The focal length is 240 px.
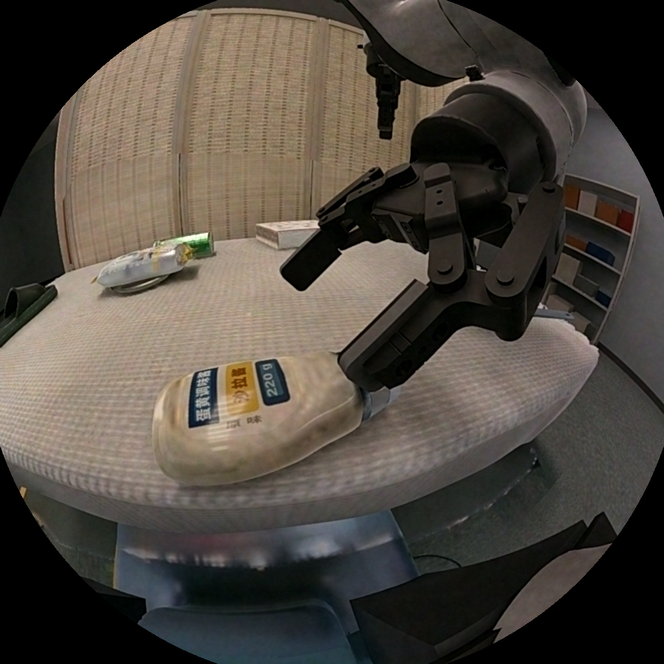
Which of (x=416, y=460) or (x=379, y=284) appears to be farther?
(x=379, y=284)

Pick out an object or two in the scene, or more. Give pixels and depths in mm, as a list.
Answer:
- cream mayonnaise bottle (244, 441): 97 mm

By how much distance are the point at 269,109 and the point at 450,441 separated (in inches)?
39.45

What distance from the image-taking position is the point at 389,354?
2.73 inches

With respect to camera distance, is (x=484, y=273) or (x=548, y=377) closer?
(x=484, y=273)

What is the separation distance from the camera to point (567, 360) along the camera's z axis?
22.7 cm

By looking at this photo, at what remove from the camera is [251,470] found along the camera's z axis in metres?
0.098

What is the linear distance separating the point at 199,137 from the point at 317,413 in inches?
36.11

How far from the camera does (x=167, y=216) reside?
24.85 inches

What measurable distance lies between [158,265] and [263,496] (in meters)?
0.391

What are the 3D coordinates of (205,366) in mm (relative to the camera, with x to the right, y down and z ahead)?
(-112, 30, 194)

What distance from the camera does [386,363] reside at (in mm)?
68

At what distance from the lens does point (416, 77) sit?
124mm

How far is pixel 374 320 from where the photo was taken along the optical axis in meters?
0.074

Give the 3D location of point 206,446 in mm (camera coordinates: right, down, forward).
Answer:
(-57, 52, 91)

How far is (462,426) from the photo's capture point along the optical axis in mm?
154

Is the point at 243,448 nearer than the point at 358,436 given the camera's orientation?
Yes

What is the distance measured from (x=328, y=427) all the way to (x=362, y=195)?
125 mm
